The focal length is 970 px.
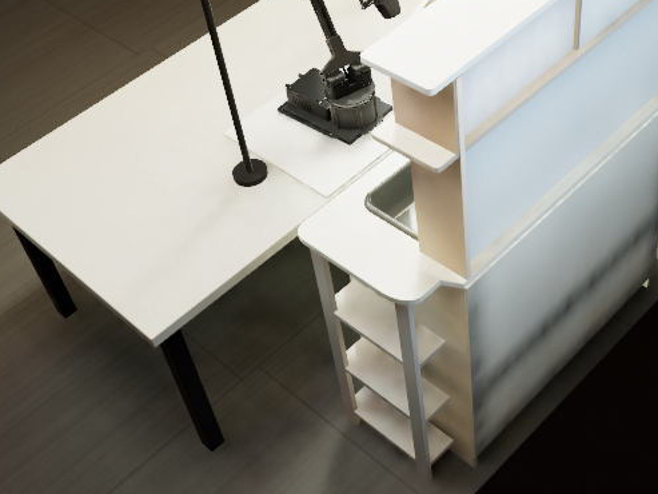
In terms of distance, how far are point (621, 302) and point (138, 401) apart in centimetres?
106.4

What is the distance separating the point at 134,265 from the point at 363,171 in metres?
0.47

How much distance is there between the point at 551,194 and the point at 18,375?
1296 millimetres

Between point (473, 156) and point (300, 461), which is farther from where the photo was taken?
point (300, 461)

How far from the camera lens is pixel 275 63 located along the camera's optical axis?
2.17 m

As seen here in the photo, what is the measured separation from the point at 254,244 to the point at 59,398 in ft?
2.22

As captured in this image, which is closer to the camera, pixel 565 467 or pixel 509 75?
pixel 509 75

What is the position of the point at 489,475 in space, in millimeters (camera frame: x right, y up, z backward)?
(312, -446, -1878)

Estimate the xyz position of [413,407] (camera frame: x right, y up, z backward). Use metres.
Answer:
(0.150, -0.287, -1.724)

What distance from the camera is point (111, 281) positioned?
1.77 m

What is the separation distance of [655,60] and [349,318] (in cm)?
69.8

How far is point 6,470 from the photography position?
204.1cm

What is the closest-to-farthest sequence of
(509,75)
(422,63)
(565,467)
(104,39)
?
(422,63), (509,75), (565,467), (104,39)

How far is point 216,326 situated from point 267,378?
20.2cm

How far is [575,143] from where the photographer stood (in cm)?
159.3

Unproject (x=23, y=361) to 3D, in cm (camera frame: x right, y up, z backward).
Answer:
(-70.3, -26.2, -224.1)

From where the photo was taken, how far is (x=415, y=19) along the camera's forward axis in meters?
1.30

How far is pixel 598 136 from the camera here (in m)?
1.64

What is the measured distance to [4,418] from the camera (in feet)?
7.01

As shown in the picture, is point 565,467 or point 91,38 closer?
point 565,467

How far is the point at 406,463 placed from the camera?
75.63 inches

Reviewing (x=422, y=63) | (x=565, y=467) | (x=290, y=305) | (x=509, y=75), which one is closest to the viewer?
(x=422, y=63)

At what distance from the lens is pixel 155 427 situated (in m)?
2.06
